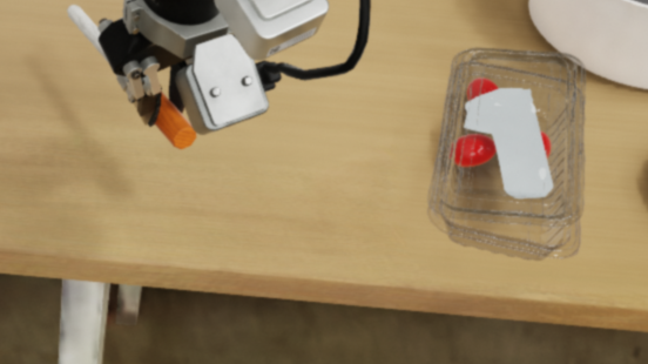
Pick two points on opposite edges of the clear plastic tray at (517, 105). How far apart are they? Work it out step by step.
True size ≈ 10.3 cm
Edge pixels: (437, 149), (585, 159)
Size in the image = √((585 − 437)² + (159 − 149)²) = 148 px
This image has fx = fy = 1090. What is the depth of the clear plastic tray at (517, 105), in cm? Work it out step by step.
Depth = focal length × true size / size in the image = 1090 × 10.3 / 148 = 75.9 cm
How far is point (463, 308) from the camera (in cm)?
73.8
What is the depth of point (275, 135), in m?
0.837
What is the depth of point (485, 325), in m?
1.683
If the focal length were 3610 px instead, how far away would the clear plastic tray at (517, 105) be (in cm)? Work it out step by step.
Depth = focal length × true size / size in the image = 3610 × 10.3 / 148 = 251.2 cm
